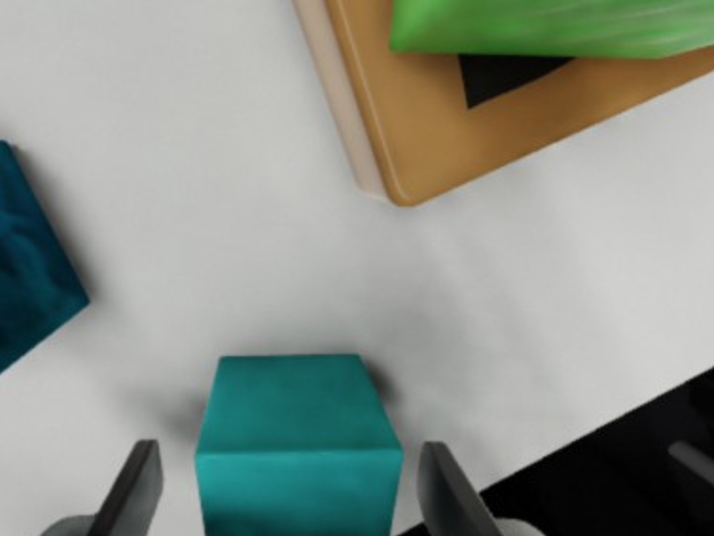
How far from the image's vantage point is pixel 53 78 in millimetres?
99

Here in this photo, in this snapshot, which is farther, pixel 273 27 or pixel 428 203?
pixel 428 203

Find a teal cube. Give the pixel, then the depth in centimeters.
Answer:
[298, 464], 8.6 centimeters

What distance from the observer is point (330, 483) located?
9.0 centimetres

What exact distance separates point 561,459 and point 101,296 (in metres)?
1.310

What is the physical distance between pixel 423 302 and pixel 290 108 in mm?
78

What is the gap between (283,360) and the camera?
131mm

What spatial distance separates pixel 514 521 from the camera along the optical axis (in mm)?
94

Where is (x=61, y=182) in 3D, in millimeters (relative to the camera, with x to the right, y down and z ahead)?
(-94, -26, 104)

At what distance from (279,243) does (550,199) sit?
0.293 ft

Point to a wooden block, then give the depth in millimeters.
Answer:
(394,141), 89 millimeters

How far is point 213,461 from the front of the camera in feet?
0.263

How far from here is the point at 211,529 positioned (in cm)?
8.6

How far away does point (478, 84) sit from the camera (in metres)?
0.090

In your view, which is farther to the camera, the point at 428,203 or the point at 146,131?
the point at 428,203

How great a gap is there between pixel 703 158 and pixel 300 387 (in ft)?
0.478

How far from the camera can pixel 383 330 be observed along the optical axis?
0.143 metres

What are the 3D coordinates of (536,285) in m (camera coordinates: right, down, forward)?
(0.059, 0.010, 0.152)
